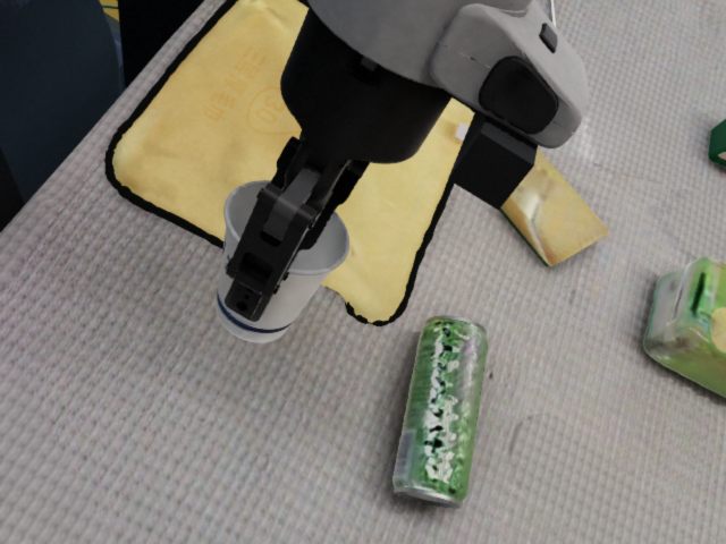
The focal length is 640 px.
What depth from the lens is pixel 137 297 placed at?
49.8cm

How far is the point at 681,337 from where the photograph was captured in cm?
56.4

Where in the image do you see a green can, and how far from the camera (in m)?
(449, 397), 0.479 m

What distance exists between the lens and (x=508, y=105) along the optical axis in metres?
0.253

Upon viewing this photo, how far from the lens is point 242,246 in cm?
29.0

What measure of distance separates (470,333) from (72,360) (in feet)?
0.990

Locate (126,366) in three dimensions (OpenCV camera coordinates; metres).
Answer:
(-0.177, 0.071, 0.477)

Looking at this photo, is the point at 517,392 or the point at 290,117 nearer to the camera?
the point at 517,392

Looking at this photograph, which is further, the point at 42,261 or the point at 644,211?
the point at 644,211

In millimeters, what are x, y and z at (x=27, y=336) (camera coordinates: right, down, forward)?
(-246, 47, 465)

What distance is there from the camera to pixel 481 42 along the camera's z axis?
23.7cm

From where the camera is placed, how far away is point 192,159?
55.3 centimetres

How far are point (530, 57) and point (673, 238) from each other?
51.8cm

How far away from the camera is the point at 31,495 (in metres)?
0.429

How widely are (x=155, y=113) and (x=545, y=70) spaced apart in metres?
0.410

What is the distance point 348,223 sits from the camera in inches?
22.48

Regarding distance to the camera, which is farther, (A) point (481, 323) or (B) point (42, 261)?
(A) point (481, 323)

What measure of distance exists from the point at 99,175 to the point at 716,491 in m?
0.612
